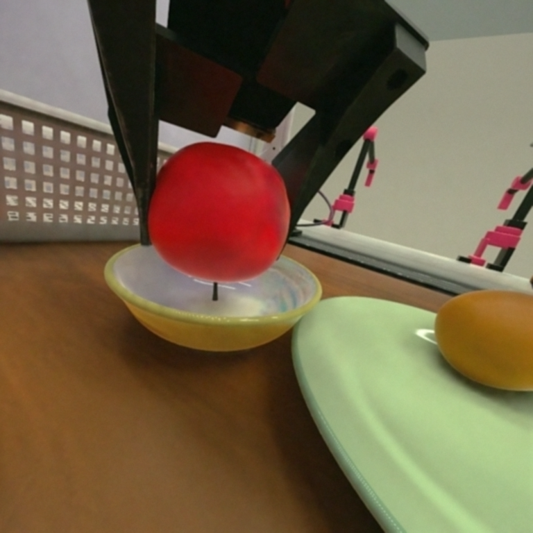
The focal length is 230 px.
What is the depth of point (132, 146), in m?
0.091
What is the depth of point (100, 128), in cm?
18.5
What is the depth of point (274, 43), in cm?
9.6
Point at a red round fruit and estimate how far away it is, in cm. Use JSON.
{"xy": [230, 205], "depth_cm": 9.5}
